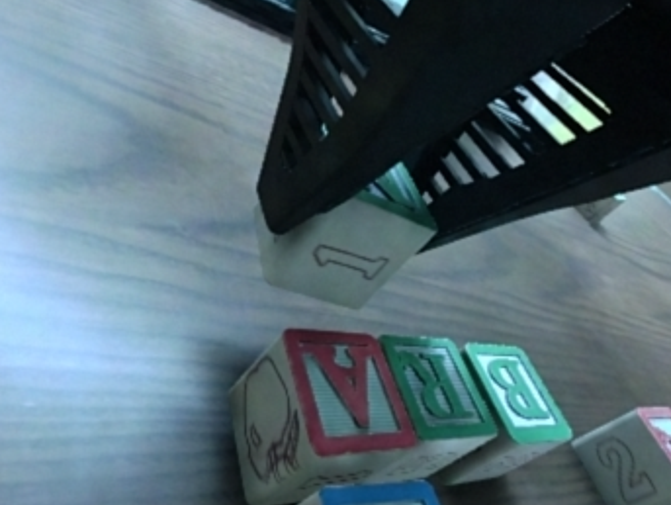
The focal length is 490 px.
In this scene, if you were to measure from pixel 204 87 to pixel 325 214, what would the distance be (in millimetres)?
158

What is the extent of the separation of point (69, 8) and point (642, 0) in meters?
0.22

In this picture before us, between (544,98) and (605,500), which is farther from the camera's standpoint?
(605,500)

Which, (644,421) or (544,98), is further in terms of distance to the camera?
(644,421)

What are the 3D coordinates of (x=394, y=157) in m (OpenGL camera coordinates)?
(0.009, 0.016, -0.082)

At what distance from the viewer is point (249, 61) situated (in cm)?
27.5

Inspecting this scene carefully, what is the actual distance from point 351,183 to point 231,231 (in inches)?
3.69

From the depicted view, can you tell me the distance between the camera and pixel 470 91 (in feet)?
0.22

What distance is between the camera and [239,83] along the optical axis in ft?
0.82

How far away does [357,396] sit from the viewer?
115mm

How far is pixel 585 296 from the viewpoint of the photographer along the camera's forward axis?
0.33 metres

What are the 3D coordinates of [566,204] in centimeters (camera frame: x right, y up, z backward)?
(4.8, 1.1, -10.6)

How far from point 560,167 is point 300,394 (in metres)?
0.07

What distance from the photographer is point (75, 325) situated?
0.390ft

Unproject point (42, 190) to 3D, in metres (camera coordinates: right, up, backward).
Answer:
(-0.086, 0.018, -0.137)

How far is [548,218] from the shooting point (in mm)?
394

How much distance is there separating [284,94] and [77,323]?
0.247 feet

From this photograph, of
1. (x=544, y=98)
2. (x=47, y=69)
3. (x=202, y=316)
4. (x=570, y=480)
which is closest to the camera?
(x=544, y=98)

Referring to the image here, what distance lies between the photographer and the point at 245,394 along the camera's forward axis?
12.4cm

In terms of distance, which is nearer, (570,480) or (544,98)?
(544,98)

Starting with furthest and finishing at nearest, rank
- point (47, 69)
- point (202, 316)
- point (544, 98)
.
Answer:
point (47, 69)
point (202, 316)
point (544, 98)

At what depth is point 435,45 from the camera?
2.36 inches

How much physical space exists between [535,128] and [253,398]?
92mm
